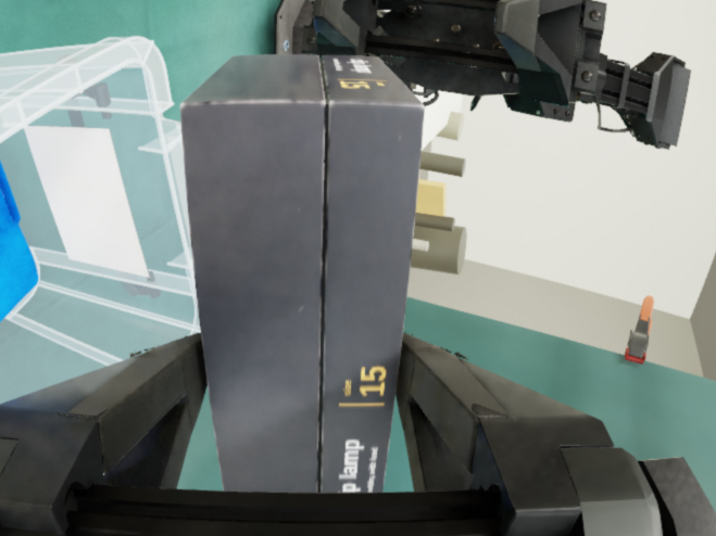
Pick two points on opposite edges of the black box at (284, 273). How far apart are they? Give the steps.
Real size ≈ 5.1 cm
Edge pixels: (194, 273), (409, 273)
Size in the image = 409 - 194 = 215 px
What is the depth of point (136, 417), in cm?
10.6
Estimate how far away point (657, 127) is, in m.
0.493
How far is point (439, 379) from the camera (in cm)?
11.7
